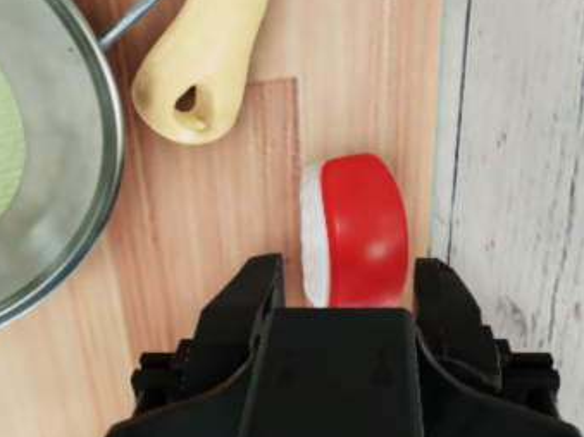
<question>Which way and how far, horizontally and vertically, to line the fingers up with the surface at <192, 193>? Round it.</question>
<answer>Left 5 cm, then up 3 cm</answer>
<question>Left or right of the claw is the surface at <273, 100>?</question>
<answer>Left</answer>
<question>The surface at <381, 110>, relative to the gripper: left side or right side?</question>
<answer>Right</answer>
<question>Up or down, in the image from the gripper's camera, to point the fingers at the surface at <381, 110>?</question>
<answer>Up</answer>
